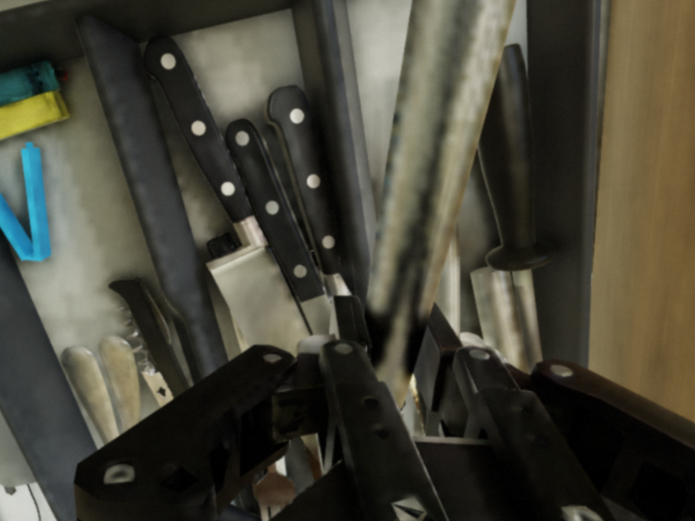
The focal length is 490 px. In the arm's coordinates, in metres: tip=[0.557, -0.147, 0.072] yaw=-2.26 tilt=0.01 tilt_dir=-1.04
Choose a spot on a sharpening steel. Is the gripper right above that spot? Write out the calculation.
Sharpening steel: pixel (501, 122)
Where the gripper would land: (352, 247)
Error right in the picture ≈ 0.067 m
Error up in the picture ≈ 0.065 m
Picture right, in the arm's axes = (cos(yaw), sin(yaw)) = (cos(-2.26), sin(-2.26)) = (-0.636, -0.772)
Picture up, in the arm's axes = (-sin(yaw), cos(yaw)) = (0.772, -0.636)
Move = error right * picture right + error up * picture up = 0.067 * (-0.636, -0.772) + 0.065 * (0.772, -0.636) = (0.008, -0.093) m
Goal = tip + move = (0.557, -0.147) + (0.008, -0.093) = (0.565, -0.240) m
Length of the move = sqrt(0.008^2 + (-0.093)^2) = 0.093 m
Lined up (within 0.02 m)? 0.093 >= 0.02, so no
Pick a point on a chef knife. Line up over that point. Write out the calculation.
Chef knife: pixel (249, 303)
Where the gripper would land: (352, 247)
Error right in the picture ≈ -0.056 m
Error up in the picture ≈ -0.042 m
Picture right, in the arm's axes = (cos(yaw), sin(yaw)) = (cos(-2.26), sin(-2.26)) = (-0.636, -0.772)
Picture up, in the arm's axes = (-sin(yaw), cos(yaw)) = (0.772, -0.636)
Move = error right * picture right + error up * picture up = -0.056 * (-0.636, -0.772) + (-0.042) * (0.772, -0.636) = (0.003, 0.070) m
Goal = tip + move = (0.557, -0.147) + (0.003, 0.070) = (0.560, -0.077) m
Length of the move = sqrt(0.003^2 + 0.070^2) = 0.070 m
Lined up before moving (within 0.02 m)? 0.070 >= 0.02, so no
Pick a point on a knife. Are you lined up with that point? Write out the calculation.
Knife: pixel (311, 177)
Where the gripper would land: (352, 247)
Error right in the picture ≈ -0.025 m
Error up in the picture ≈ 0.033 m
Picture right, in the arm's axes = (cos(yaw), sin(yaw)) = (cos(-2.26), sin(-2.26)) = (-0.636, -0.772)
Picture up, in the arm's axes = (-sin(yaw), cos(yaw)) = (0.772, -0.636)
Move = error right * picture right + error up * picture up = -0.025 * (-0.636, -0.772) + 0.033 * (0.772, -0.636) = (0.041, -0.002) m
Goal = tip + move = (0.557, -0.147) + (0.041, -0.002) = (0.598, -0.149) m
Length of the move = sqrt(0.041^2 + (-0.002)^2) = 0.041 m
Lined up (within 0.02 m)? 0.041 >= 0.02, so no
